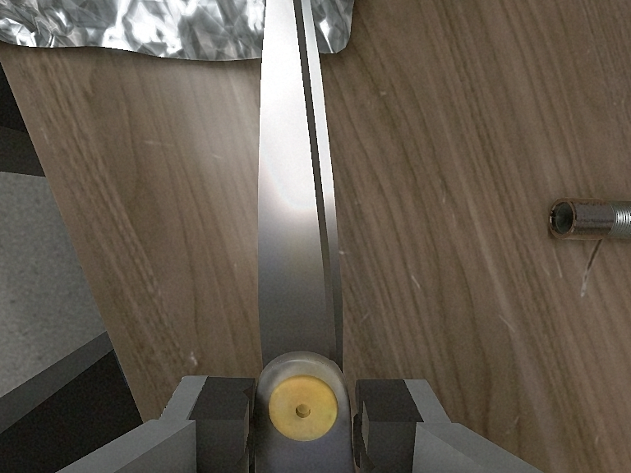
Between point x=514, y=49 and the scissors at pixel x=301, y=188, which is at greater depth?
point x=514, y=49

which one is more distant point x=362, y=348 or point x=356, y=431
point x=362, y=348

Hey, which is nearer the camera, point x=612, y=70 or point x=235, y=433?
point x=235, y=433

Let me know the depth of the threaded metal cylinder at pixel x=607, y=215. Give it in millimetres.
around 213 mm

